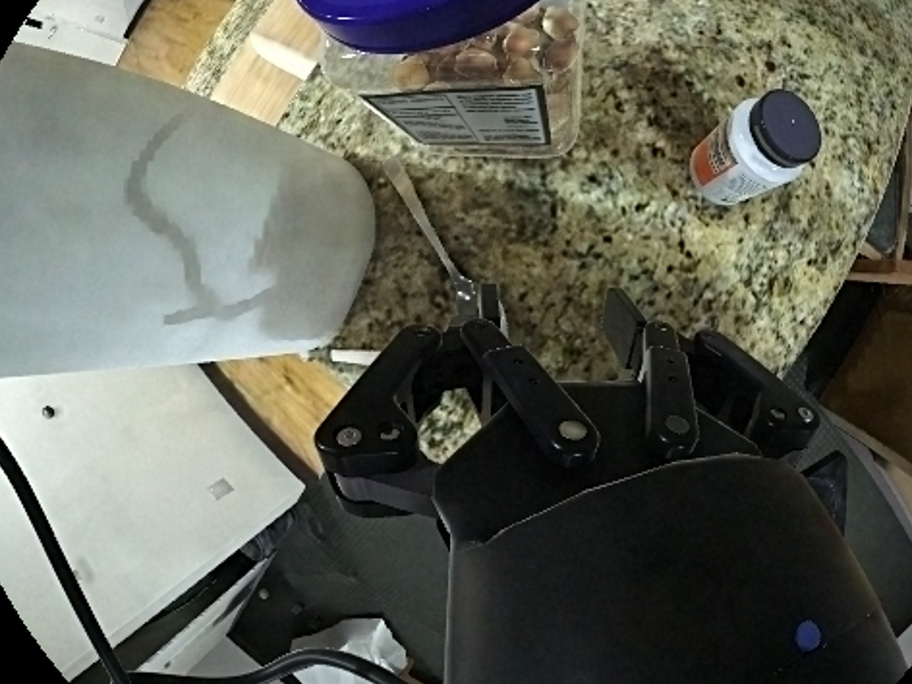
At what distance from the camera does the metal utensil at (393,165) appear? 27.3 centimetres
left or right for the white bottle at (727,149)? right
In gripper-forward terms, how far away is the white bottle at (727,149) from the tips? 2.8 centimetres
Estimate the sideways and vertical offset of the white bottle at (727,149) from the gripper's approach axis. right 10.2 centimetres, then up 8.0 centimetres
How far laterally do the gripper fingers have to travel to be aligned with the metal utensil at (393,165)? left 10.2 centimetres
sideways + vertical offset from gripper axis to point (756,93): right 18.4 centimetres, then up 13.7 centimetres
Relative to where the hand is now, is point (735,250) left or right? right
